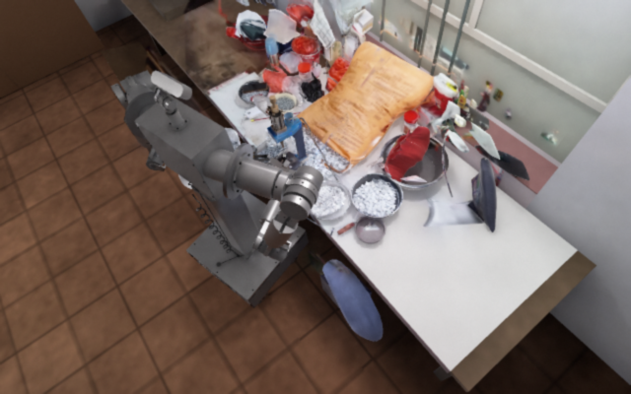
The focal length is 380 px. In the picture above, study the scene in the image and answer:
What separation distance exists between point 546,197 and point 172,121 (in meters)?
1.710

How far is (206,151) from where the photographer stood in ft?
4.474

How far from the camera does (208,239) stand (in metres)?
2.321

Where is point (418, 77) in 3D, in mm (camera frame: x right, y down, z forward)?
(594, -690, 2200)

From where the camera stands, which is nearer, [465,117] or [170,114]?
[170,114]

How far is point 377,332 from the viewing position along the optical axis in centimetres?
219.2

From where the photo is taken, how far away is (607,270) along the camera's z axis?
70.05 inches

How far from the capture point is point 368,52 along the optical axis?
233.6 cm

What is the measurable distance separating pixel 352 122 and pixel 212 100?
1008 millimetres

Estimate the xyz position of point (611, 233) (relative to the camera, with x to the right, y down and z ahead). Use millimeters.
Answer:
(1278, 159, 1647)

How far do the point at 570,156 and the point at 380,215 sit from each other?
873 millimetres

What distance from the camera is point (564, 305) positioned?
2.189 meters

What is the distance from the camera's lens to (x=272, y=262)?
2212mm

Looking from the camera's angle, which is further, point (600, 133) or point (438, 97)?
point (438, 97)

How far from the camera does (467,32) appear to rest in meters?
1.934

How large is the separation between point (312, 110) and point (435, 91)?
735 mm

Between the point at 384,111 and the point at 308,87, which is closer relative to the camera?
the point at 384,111
